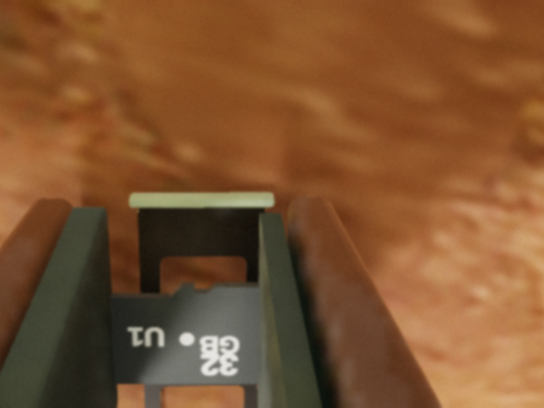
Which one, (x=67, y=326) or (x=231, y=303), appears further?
(x=231, y=303)

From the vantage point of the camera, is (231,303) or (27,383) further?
(231,303)

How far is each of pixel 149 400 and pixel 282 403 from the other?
4.7 cm

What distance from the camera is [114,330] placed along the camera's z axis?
0.079 m

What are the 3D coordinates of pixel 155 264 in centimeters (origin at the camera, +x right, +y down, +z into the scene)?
(-1.3, 0.7, 8.9)

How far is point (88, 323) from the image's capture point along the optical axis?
64 mm

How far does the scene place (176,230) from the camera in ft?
0.289

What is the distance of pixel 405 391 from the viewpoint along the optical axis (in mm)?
47

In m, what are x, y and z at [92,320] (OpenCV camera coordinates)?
(-0.014, 0.009, 0.067)

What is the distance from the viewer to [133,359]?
8.0 cm

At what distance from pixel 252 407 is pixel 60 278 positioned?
0.042 meters

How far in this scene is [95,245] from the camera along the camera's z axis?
68mm

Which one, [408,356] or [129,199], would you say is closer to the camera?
[408,356]

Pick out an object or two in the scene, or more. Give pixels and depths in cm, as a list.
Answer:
- black memory card [214, 352]: 8.0 cm
- black sim tray [182, 213]: 8.7 cm

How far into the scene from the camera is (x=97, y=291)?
6.9 centimetres

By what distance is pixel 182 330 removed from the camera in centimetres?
7.9
